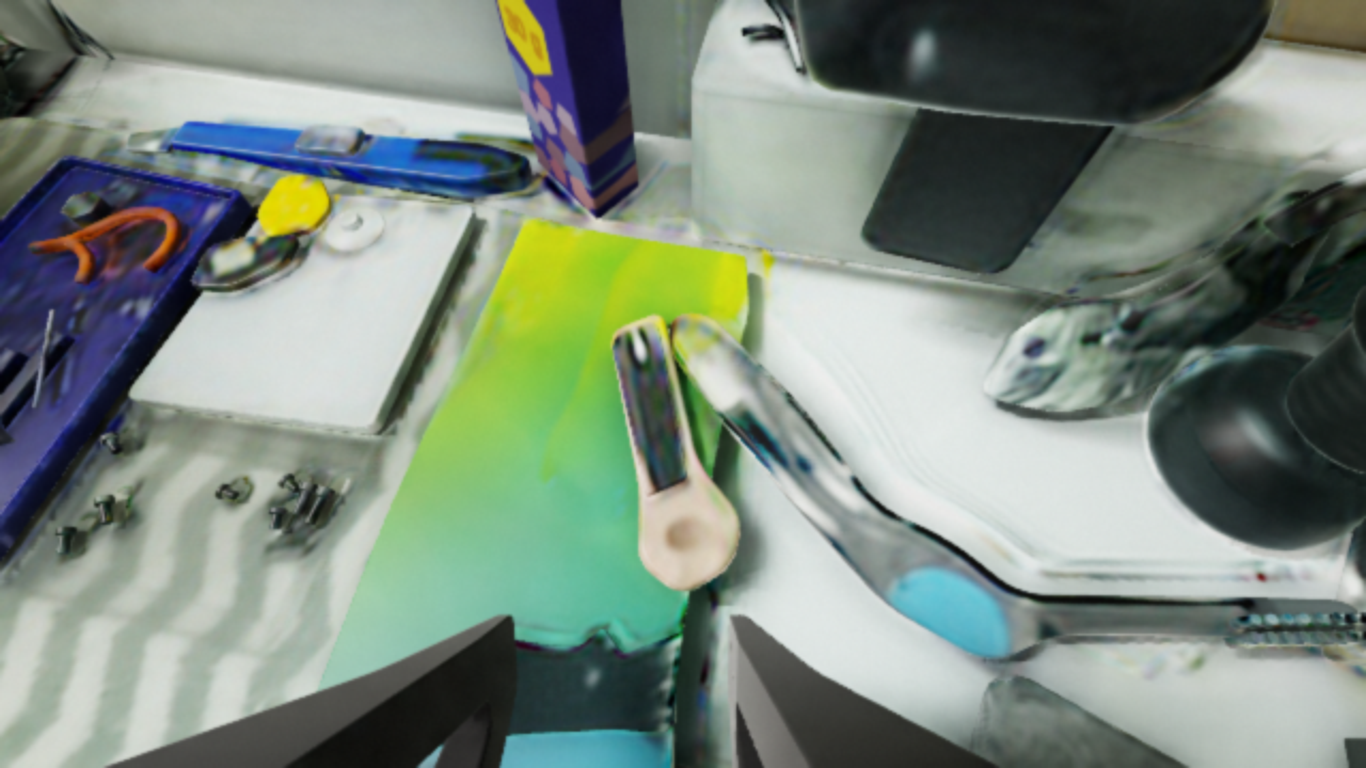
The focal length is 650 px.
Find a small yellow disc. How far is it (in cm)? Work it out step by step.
Location: (299, 201)
Edges: (260, 205), (332, 205)
Apparent size = 332 - 260 = 72 px
True size ≈ 2.2 cm
Depth = focal length * true size / apparent size = 650 * 2.2 / 72 = 19.9 cm
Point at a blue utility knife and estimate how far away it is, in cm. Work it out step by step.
Location: (376, 167)
Edges: (164, 130), (530, 178)
Apparent size = sqrt((530 - 164)^2 + (178 - 130)^2) = 369 px
True size ≈ 13.2 cm
Depth = focal length * true size / apparent size = 650 * 13.2 / 369 = 23.3 cm
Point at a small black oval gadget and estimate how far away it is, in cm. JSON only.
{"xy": [274, 250], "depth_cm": 19.0}
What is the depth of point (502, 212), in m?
0.211
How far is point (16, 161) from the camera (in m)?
0.224
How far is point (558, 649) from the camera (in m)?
0.142
